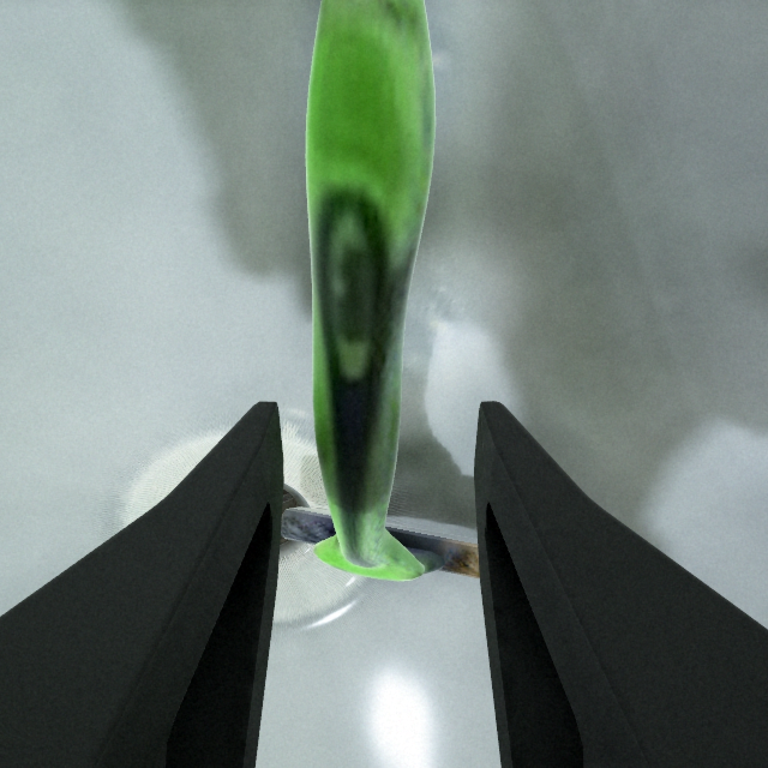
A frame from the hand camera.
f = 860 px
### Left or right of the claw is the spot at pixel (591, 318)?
My answer: right.

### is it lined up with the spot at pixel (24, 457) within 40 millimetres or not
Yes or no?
no

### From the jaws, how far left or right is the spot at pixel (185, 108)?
Maybe 23 millimetres left.

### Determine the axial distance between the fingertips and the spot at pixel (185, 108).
7 millimetres more.

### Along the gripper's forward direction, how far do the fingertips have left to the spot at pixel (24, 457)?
Around 16 millimetres to go.

